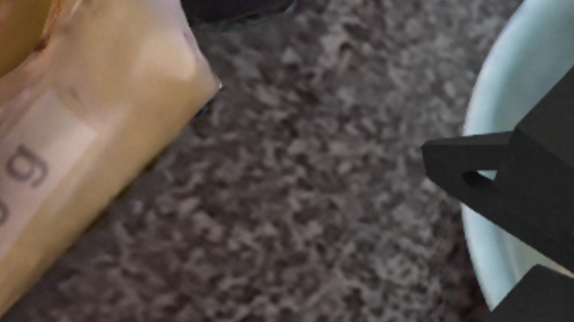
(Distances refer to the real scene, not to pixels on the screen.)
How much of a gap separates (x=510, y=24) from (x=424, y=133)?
10.6 cm

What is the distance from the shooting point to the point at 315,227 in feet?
2.611

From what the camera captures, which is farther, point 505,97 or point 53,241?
point 53,241

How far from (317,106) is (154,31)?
0.085 m

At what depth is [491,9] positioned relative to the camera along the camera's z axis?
85.3cm

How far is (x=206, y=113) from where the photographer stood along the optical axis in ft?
2.711

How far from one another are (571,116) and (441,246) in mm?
392

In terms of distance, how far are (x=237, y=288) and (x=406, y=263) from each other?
0.244 ft

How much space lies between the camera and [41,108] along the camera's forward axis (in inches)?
30.57

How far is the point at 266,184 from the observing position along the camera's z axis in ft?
2.648

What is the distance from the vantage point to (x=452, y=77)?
83.4 centimetres

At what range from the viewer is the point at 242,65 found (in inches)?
33.04

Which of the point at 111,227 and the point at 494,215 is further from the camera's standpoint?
the point at 111,227

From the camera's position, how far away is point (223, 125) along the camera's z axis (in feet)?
2.700

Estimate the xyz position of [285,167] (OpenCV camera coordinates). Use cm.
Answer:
(-0.1, 0.3, 81.1)

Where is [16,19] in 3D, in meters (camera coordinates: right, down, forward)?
(-0.122, -0.064, 0.811)

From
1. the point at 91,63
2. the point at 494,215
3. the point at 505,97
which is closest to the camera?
the point at 494,215
